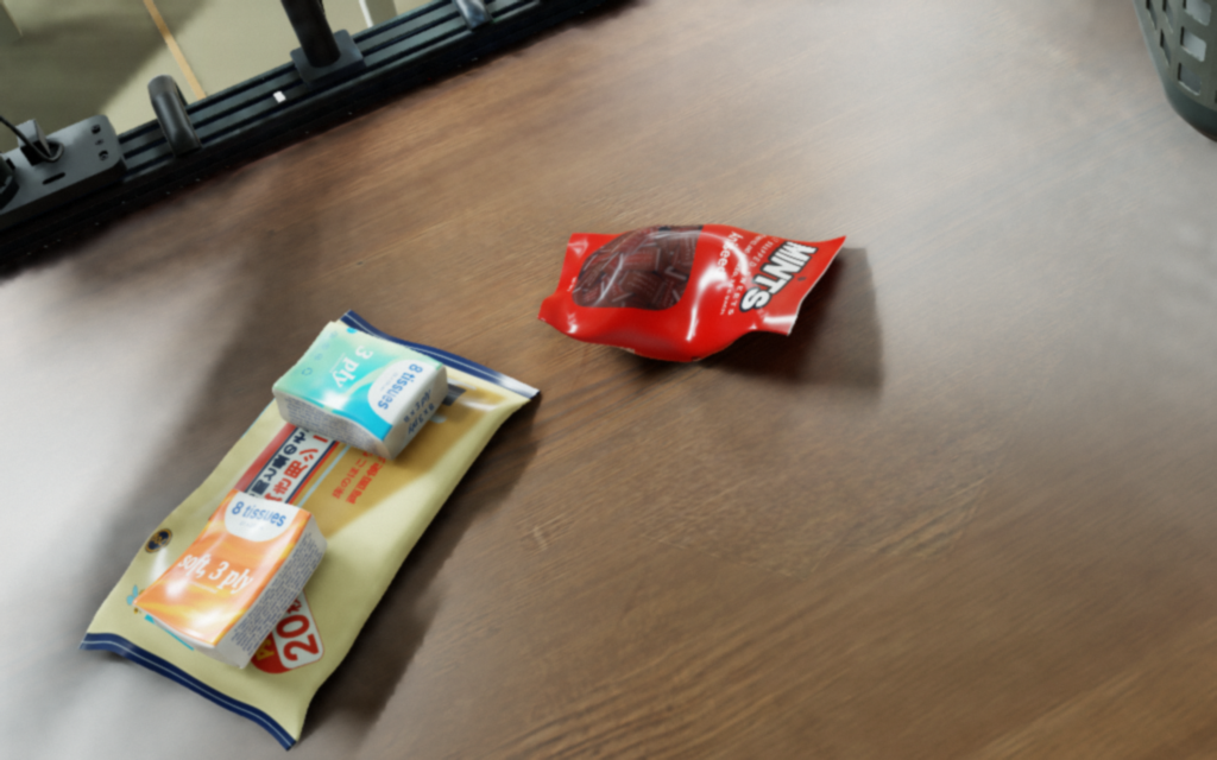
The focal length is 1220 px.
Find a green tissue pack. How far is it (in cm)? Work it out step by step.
Location: (391, 401)
Endpoints: (293, 366), (431, 415)
Size in pixels = sqrt((431 - 293)^2 + (415 - 366)^2) = 146 px
Real size ≈ 7.5 cm
Depth = focal length * real size / size in pixels = 1220 * 7.5 / 146 = 62.7 cm
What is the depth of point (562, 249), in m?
0.721
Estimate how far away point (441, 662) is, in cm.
55.7
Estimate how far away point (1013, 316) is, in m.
0.623
